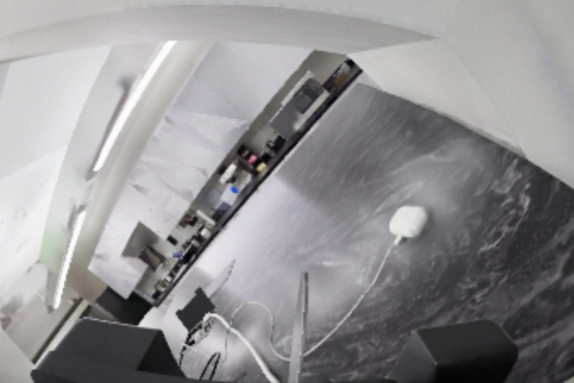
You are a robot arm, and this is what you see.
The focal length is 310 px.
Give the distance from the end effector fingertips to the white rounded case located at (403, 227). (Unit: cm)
27.1
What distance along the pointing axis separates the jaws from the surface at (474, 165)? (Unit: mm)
229
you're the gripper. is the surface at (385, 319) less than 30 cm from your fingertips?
Yep
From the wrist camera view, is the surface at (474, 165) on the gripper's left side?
Nope
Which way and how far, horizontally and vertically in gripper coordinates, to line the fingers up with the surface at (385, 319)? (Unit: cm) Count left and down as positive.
-11.2, 8.8
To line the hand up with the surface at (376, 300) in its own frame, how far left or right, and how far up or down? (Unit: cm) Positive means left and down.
-11.2, 8.7
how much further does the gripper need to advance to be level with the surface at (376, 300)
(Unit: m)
0.186
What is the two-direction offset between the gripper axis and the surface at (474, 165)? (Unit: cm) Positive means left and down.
-24.5, -7.3
